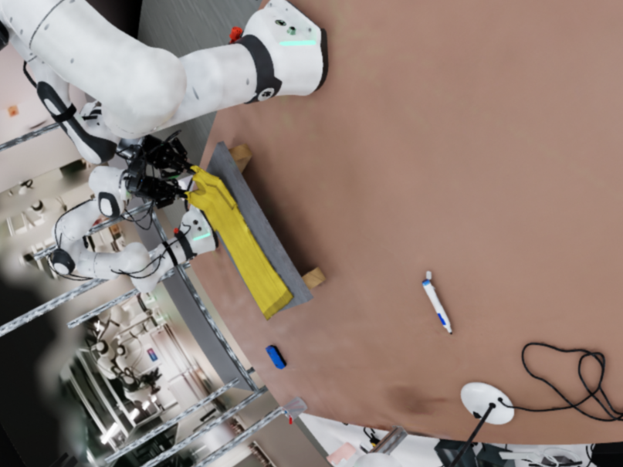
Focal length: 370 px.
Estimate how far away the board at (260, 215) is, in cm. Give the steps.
Actual size ≈ 48.2 cm
Edges: (222, 141), (306, 302)
Size in pixels = √((306 − 222)² + (302 − 141)²) = 182 px
Distance = focal length × actual size / size in pixels = 370 × 48.2 / 182 = 98.0 cm
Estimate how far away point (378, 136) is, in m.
0.658
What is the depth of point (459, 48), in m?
0.482
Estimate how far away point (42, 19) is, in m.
0.328
